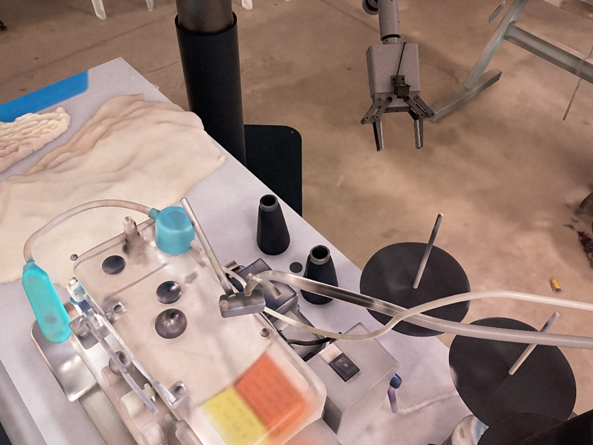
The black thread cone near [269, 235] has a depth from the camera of 800 mm.
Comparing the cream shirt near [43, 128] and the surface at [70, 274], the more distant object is the cream shirt near [43, 128].
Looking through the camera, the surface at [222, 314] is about 395 mm away.
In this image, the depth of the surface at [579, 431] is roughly 338 mm.
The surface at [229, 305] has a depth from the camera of 394 mm.
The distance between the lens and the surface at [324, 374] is 490 mm.
